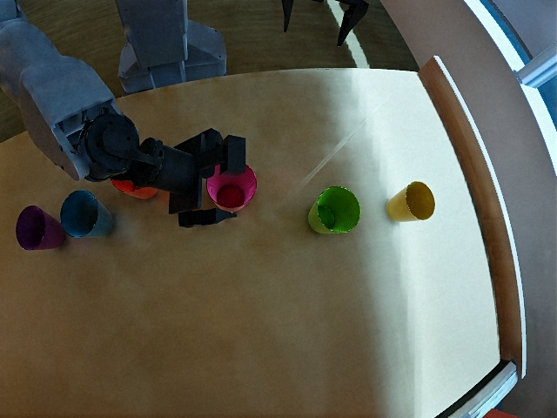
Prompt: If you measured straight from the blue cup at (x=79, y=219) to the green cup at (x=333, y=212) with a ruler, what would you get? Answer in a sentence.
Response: My estimate is 46.5 centimetres.

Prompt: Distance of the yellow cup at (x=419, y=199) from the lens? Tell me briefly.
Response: 50.0 centimetres from the camera.

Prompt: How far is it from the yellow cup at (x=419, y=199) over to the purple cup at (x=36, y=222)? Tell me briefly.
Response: Close to 75.6 centimetres.

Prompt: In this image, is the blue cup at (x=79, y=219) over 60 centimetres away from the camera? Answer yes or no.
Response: no

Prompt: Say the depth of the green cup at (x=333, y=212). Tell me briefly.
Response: 50.2 centimetres, roughly.

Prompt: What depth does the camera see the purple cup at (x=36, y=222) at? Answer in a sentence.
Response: Its depth is about 35.4 centimetres.

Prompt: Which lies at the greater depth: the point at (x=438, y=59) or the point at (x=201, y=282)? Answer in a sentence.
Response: The point at (x=438, y=59) is deeper.

